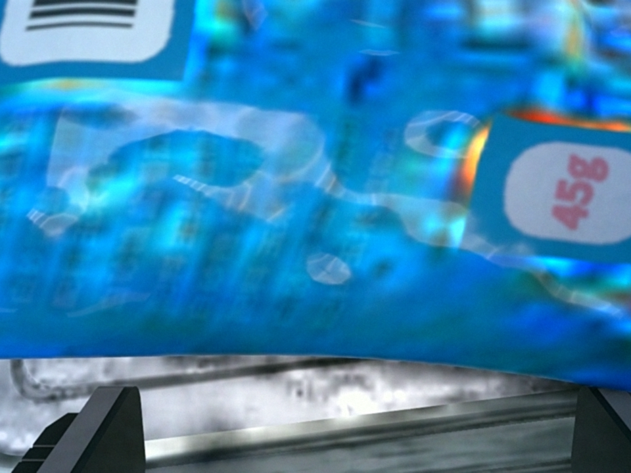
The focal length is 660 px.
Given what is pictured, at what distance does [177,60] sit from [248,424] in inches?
3.57

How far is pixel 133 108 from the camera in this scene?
115 mm

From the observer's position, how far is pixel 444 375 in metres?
0.164

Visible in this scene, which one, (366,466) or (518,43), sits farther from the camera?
(366,466)

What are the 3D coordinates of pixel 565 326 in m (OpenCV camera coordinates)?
(0.043, 0.016, 0.113)

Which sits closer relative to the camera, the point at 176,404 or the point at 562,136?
the point at 562,136

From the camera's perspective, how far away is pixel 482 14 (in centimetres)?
11.6

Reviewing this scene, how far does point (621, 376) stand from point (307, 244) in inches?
2.44

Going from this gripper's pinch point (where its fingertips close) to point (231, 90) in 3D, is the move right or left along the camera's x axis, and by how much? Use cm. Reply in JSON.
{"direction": "left", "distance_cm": 2.3}

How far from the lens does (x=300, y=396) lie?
0.538ft

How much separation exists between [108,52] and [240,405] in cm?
8.9

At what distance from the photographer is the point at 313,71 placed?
113mm

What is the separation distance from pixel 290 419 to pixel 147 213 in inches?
2.93

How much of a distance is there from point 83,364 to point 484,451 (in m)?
0.100

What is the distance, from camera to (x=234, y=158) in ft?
0.367

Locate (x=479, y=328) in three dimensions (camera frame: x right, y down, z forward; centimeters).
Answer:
(2.9, 1.6, 11.6)

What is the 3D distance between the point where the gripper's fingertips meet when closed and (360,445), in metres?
0.028

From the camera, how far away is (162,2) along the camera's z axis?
119mm

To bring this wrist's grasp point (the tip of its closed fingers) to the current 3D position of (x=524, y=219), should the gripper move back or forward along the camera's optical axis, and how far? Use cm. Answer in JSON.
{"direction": "back", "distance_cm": 2.4}

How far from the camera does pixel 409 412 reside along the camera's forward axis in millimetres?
163

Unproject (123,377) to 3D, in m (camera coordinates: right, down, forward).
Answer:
(-0.048, 0.035, 0.165)

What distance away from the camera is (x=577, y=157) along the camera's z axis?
0.371ft

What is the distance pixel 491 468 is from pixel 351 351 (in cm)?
5.1

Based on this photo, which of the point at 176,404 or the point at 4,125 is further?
the point at 176,404

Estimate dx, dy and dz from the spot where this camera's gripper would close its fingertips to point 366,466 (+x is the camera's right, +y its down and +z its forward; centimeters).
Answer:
(0.3, 1.7, 1.5)
